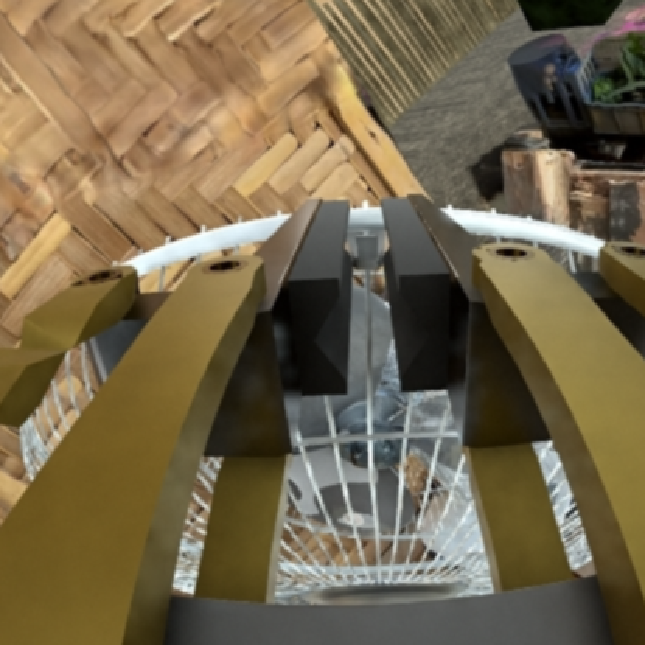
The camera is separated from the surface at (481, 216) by 13.7 cm.
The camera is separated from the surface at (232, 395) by 6.1 cm.
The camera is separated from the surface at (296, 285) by 6.9 cm.
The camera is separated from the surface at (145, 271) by 15.4 cm.
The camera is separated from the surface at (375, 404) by 50.7 cm.
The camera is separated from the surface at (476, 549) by 69.5 cm.
